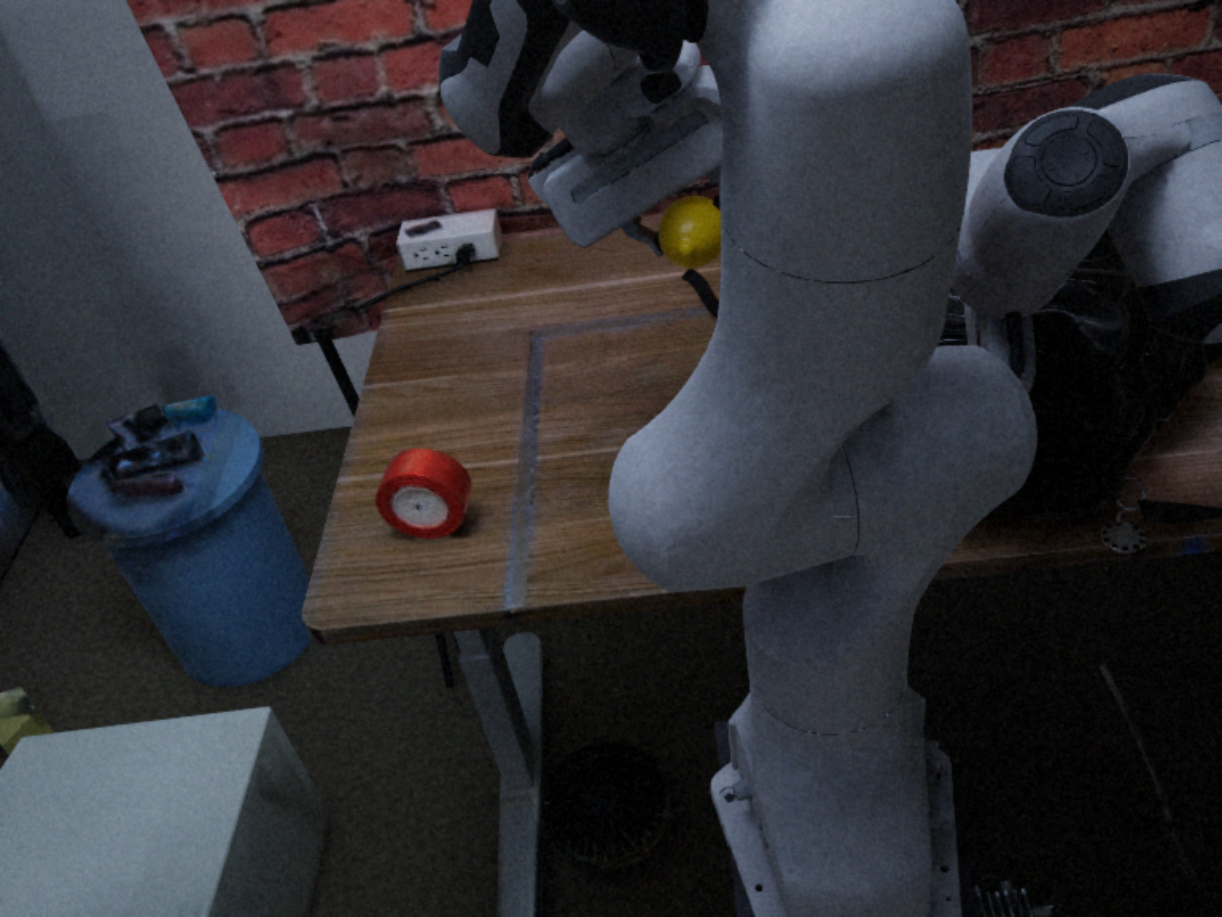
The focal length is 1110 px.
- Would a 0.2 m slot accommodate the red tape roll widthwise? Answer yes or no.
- Yes.
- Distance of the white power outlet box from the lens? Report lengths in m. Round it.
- 1.6 m.
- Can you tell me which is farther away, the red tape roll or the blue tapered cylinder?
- The blue tapered cylinder.
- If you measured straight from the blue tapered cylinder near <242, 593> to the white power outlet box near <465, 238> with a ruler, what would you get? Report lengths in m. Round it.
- 0.9 m.
